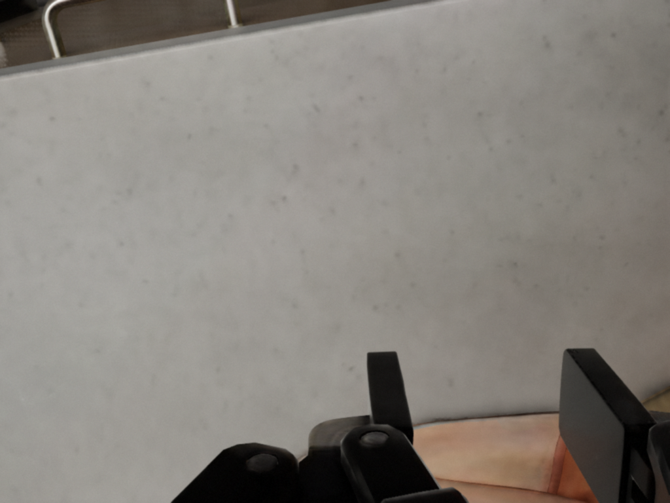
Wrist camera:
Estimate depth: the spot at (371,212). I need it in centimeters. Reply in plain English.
It's 34.0 cm away.
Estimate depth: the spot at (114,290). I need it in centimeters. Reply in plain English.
It's 36.0 cm away.
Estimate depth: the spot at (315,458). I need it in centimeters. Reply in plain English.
It's 13.1 cm away.
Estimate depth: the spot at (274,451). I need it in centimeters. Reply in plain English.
It's 12.3 cm away.
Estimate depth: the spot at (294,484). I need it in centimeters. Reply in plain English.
It's 11.8 cm away.
